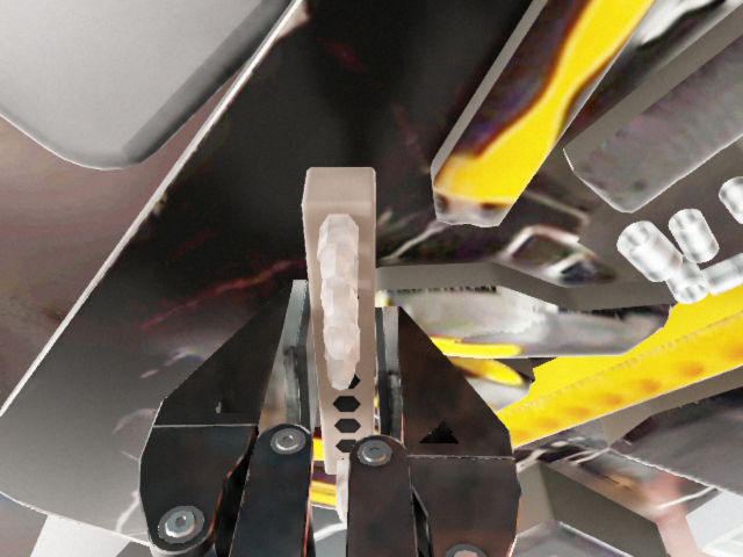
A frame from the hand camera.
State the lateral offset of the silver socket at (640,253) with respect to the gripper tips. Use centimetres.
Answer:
Roughly 8.6 cm to the right for the silver socket at (640,253).
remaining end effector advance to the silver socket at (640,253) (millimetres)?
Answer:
58 mm in the pointing direction.
